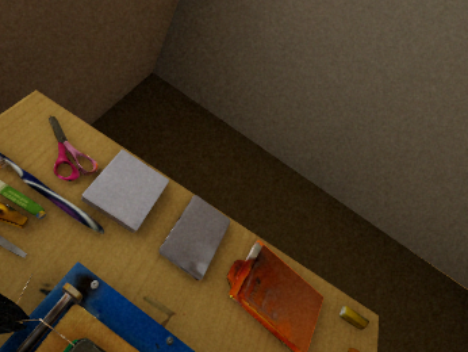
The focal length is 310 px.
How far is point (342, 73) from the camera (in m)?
1.252
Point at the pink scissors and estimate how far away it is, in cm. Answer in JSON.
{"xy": [64, 157], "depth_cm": 45.8}
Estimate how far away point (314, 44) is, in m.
1.215
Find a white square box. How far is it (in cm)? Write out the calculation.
Position in the image: (111, 194)
Endpoints: (107, 216), (143, 162)
Size in pixels = sqrt((143 - 107)^2 + (216 - 162)^2) = 65 px
Physical size: about 9.8 cm
Depth = focal length * physical size / size in pixels = 310 * 9.8 / 65 = 46.7 cm
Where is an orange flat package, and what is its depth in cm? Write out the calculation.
Position in the image: (282, 294)
Endpoints: (235, 260), (313, 329)
Size in pixels = sqrt((313 - 235)^2 + (329 - 260)^2) = 104 px
Physical size: about 15.9 cm
Depth = focal length * physical size / size in pixels = 310 * 15.9 / 104 = 47.4 cm
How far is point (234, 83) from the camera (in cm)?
149.8
